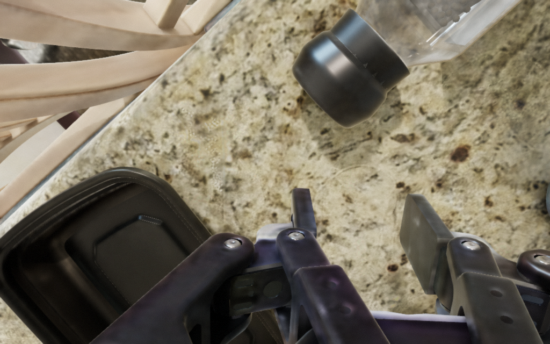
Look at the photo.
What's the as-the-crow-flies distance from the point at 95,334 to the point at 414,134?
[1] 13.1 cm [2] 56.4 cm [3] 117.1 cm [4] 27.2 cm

4

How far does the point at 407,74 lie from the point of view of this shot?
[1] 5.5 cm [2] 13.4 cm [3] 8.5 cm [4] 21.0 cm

4

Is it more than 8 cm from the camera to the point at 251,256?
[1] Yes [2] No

1

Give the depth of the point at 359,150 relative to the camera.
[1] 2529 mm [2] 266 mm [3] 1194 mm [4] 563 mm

2

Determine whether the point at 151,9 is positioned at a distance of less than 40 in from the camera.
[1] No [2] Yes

2

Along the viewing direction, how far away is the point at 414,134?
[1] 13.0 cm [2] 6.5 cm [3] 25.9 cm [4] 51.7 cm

3

